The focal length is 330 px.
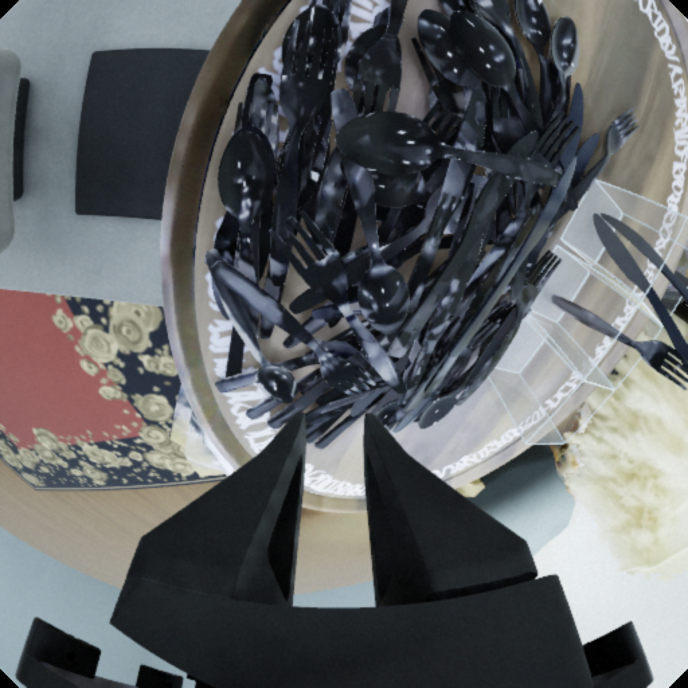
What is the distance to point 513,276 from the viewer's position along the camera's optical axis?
207 millimetres

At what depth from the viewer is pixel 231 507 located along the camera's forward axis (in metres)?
0.053

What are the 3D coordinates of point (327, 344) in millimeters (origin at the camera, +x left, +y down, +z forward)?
(12, 0, 240)

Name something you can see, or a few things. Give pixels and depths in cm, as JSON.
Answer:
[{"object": "black knife", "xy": [497, 192], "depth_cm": 15.8}, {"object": "black utensil", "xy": [384, 249], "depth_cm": 18.2}]

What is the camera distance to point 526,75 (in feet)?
0.433

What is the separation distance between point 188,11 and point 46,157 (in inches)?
9.19

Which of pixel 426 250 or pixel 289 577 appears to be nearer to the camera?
pixel 289 577

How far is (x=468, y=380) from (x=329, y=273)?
0.166m

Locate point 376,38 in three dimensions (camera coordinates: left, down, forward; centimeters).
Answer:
(-1.8, -17.0, 12.4)

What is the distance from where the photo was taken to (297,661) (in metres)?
0.028

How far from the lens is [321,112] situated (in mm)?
156

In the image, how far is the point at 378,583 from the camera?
77mm

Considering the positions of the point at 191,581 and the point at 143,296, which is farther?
the point at 143,296

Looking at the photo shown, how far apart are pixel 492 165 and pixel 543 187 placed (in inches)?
4.02

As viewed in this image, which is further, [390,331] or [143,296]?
[143,296]

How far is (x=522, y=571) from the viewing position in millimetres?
36

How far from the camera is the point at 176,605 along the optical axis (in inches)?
1.23

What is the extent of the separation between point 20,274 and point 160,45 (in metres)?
0.359
